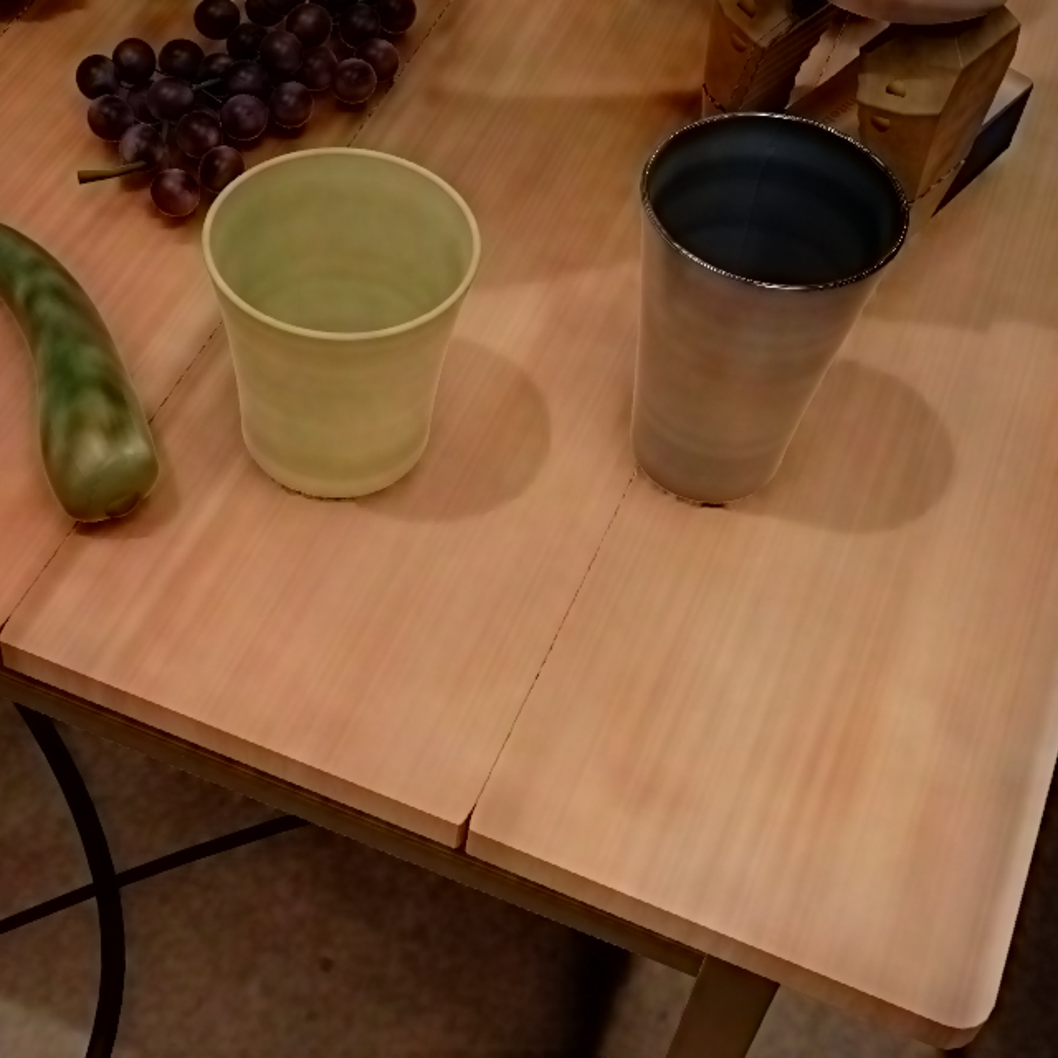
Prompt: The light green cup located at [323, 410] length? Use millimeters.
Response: 104 mm

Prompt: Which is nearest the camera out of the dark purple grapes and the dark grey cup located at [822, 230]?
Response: the dark grey cup

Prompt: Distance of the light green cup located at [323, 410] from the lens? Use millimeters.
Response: 542 mm

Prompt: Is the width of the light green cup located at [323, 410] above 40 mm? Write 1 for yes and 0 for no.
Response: 1

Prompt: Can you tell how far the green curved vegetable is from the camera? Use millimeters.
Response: 556 mm

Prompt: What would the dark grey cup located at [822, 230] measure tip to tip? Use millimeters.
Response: 115 mm

